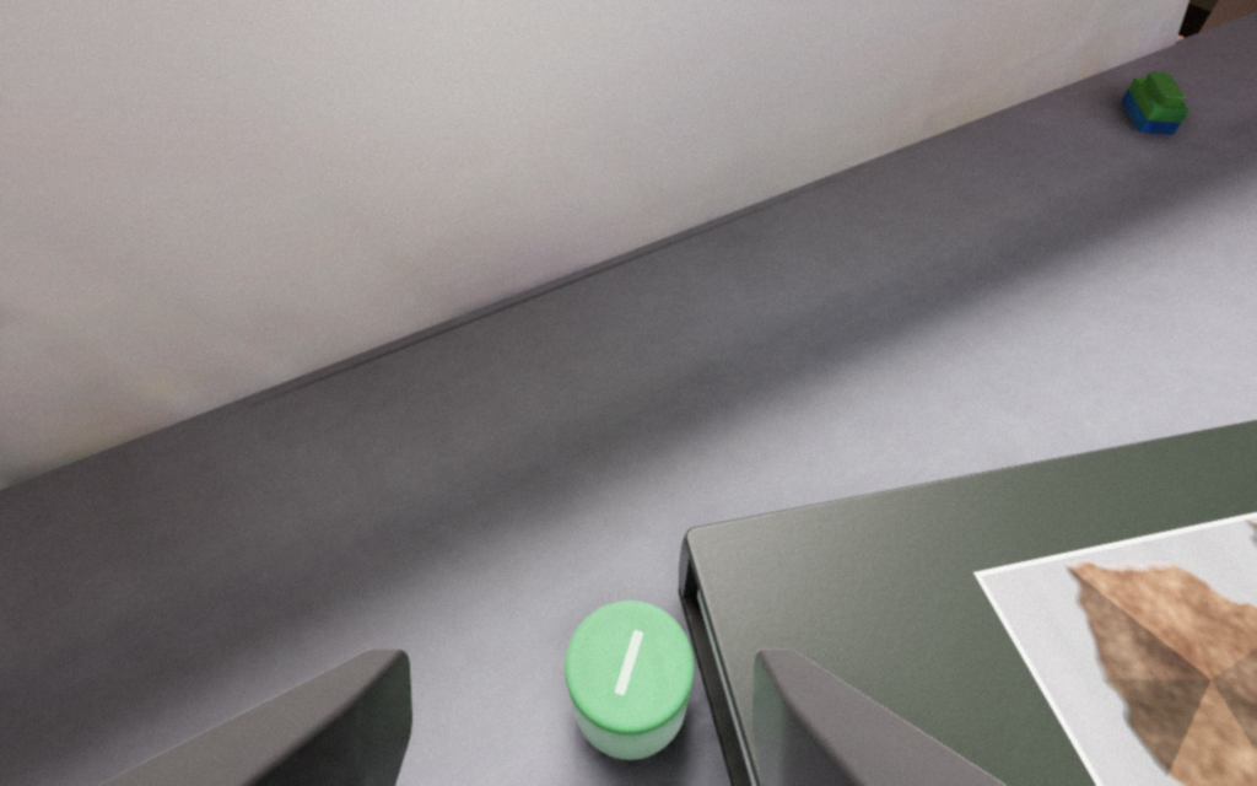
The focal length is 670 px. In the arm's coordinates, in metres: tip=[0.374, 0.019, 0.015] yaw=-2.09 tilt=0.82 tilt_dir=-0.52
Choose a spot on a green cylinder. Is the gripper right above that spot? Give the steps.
Green cylinder: at (643, 666)
Spot straight below the gripper: below the picture
Error right in the picture ≈ 0.008 m
Error up in the picture ≈ 0.024 m
Picture right, in the arm's axes = (cos(yaw), sin(yaw)) = (cos(-2.09), sin(-2.09)) = (-0.496, -0.868)
Picture up, in the arm's axes = (-sin(yaw), cos(yaw)) = (0.868, -0.496)
Move = error right · picture right + error up · picture up = 0.008 · (-0.496, -0.868) + 0.024 · (0.868, -0.496) = (0.017, -0.019) m
Target = tip + move = (0.374, 0.019) + (0.017, -0.019) = (0.391, 0.000) m
Distance to move = √(0.017² + (-0.019)²) = 0.025 m
Lined up (within 0.02 m)? 0.025 ≥ 0.02, so no
